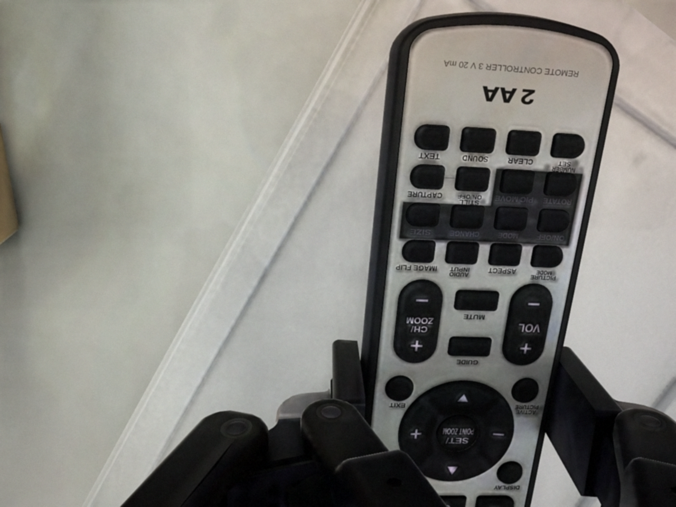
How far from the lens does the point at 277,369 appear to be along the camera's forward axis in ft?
0.700

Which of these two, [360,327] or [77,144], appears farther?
[77,144]

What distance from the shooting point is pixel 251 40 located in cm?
28.8

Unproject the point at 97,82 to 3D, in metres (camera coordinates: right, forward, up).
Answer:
(-0.114, 0.283, 0.081)

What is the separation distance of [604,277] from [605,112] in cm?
10.5

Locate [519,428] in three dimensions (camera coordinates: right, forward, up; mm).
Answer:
(48, 157, -46)

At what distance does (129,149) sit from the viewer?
11.62 inches

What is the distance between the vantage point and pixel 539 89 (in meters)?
0.130

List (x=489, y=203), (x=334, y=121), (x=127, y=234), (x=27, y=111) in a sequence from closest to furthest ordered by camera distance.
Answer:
(x=489, y=203) → (x=334, y=121) → (x=27, y=111) → (x=127, y=234)

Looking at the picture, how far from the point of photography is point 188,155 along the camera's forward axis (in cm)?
30.0

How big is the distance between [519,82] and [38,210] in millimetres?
253

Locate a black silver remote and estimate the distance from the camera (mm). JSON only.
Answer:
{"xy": [451, 179], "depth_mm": 134}

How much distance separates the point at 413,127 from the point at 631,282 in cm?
13.9

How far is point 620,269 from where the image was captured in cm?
22.2

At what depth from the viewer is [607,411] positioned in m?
0.128

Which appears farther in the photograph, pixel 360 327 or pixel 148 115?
pixel 148 115

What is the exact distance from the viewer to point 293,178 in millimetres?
188

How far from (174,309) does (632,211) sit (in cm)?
22.8
